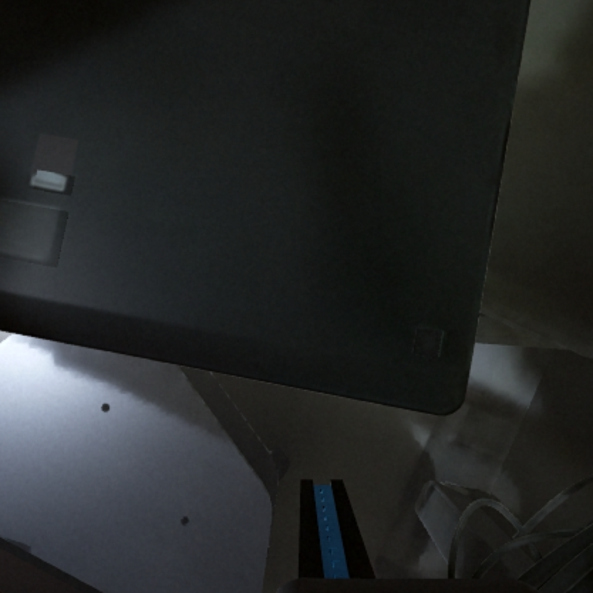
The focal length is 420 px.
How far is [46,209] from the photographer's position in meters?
0.185

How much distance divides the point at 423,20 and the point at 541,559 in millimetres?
244

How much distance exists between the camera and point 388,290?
0.180m

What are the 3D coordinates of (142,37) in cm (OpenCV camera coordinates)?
(-6.9, -11.6, 19.1)

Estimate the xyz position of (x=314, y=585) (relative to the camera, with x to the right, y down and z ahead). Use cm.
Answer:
(0.2, 2.4, 3.5)

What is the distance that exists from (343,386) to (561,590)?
12.2 cm

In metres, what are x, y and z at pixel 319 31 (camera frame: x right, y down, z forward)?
(0.010, -0.116, 0.189)

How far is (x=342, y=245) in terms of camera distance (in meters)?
0.182

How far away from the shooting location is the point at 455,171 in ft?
0.601

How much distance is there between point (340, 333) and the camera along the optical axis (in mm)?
179

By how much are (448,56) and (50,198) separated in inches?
7.26

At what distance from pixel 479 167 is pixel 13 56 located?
0.213 meters

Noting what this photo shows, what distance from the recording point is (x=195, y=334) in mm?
181

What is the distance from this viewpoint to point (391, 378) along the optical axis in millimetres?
179

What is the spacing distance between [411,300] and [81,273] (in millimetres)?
142

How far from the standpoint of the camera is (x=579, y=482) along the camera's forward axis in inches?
7.85

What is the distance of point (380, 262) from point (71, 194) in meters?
0.138

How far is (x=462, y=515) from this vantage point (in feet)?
0.653
